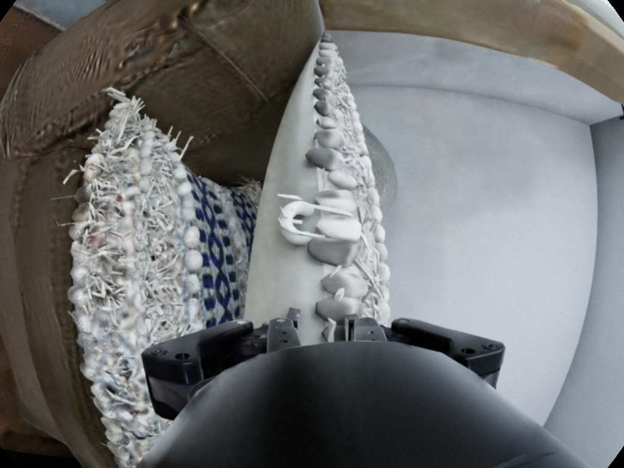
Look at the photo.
From the viewpoint of this photo, the surface at (591, 232) is 0.937 m away.
From the viewpoint of this photo, the surface at (209, 175) is 0.529 m away.
From the viewpoint of this photo, the surface at (134, 346) is 0.152 m away.
From the viewpoint of this photo, the surface at (148, 275) is 0.165 m away.
From the viewpoint of this photo, the surface at (392, 262) is 1.106 m away.
From the viewpoint of this photo, the surface at (545, 259) is 1.003 m away.
